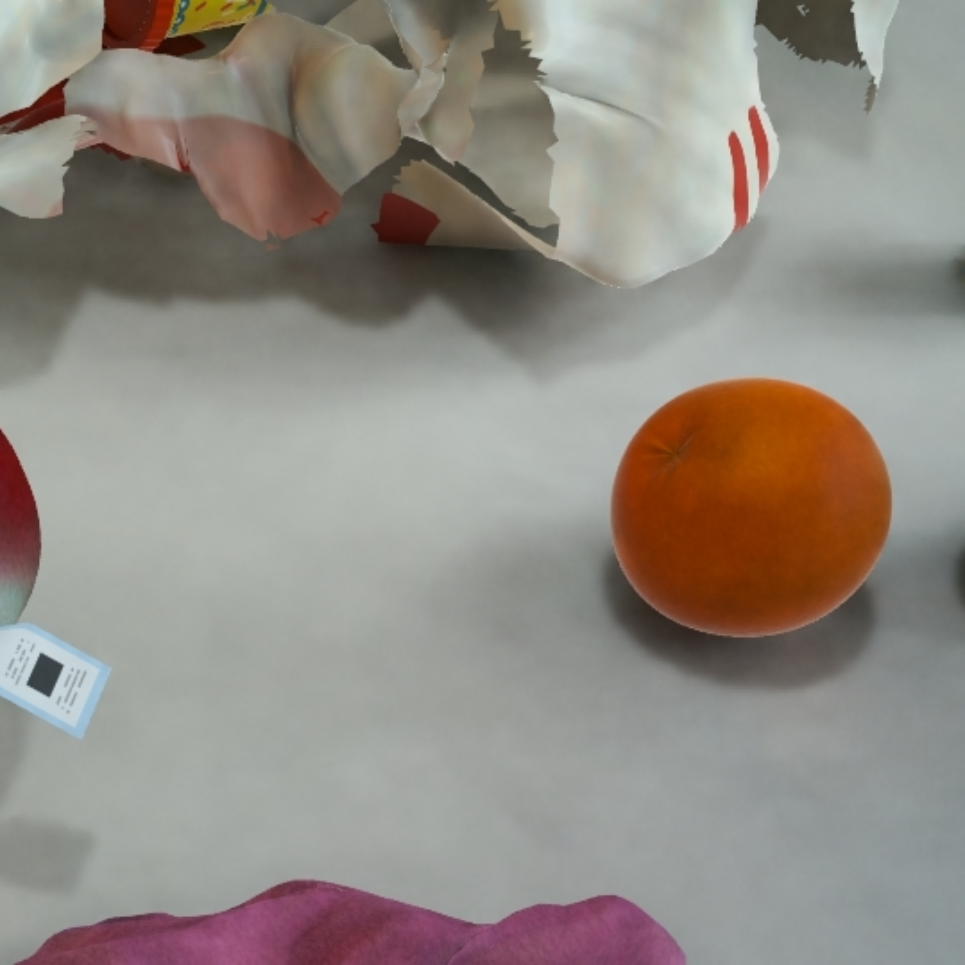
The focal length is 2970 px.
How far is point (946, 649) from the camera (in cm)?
84.1
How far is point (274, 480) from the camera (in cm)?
88.1
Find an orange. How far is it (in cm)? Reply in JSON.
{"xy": [724, 461], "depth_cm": 79.9}
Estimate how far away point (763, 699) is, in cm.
82.1
